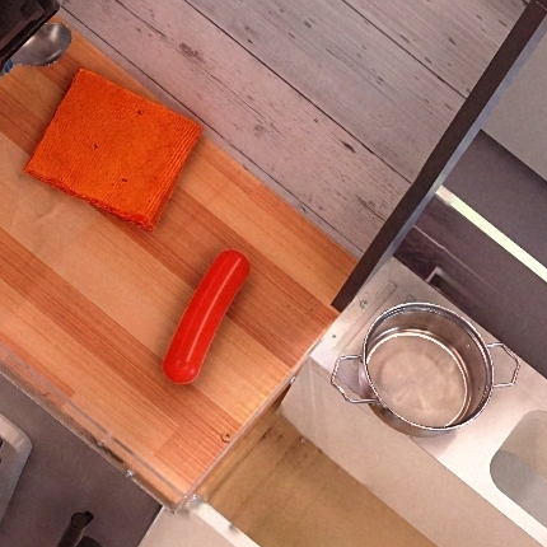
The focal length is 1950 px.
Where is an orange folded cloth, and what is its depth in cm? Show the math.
Position in the image: (106, 154)
Endpoints: (50, 118), (177, 180)
Apparent span = √((177 - 50)² + (180 - 118)²) = 141 px
True span ≈ 10.2 cm
Distance from the camera = focal length × true span / apparent span = 1950 × 10.2 / 141 = 141.1 cm
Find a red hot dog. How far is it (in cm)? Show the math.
Position in the image: (223, 271)
Endpoints: (187, 306), (220, 323)
Apparent span = √((220 - 187)² + (323 - 306)²) = 37 px
True span ≈ 2.6 cm
Distance from the camera = focal length × true span / apparent span = 1950 × 2.6 / 37 = 137.0 cm
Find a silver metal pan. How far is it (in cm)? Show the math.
Position in the image: (424, 392)
Endpoints: (372, 323), (474, 418)
Apparent span = √((474 - 372)² + (418 - 323)²) = 139 px
True span ≈ 9.7 cm
Distance from the camera = focal length × true span / apparent span = 1950 × 9.7 / 139 = 136.1 cm
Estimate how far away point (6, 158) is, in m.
1.393
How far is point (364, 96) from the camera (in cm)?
131.4
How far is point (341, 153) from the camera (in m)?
1.370
